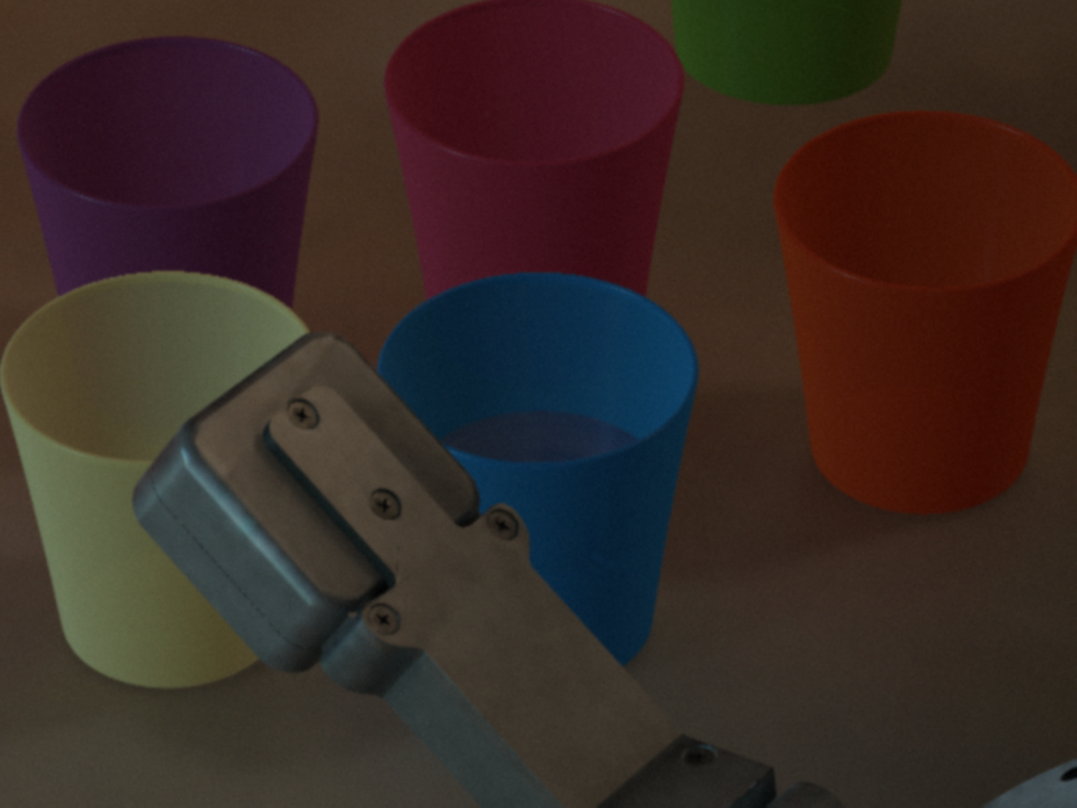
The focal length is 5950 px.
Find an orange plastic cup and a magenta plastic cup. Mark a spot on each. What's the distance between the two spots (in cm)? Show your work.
Orange plastic cup: at (897, 329), depth ≈ 147.4 cm
Magenta plastic cup: at (551, 79), depth ≈ 158.6 cm
Difference across the image ≈ 10.3 cm
Depth difference = 158.6 - 147.4 = 11.2 cm
Total distance = sqrt(difference across the image^2 + depth difference^2) = sqrt(10.3^2 + 11.2^2) = 15.2 cm
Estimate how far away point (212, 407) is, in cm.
97.1
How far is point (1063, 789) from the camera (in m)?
0.917
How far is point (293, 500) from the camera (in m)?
0.967
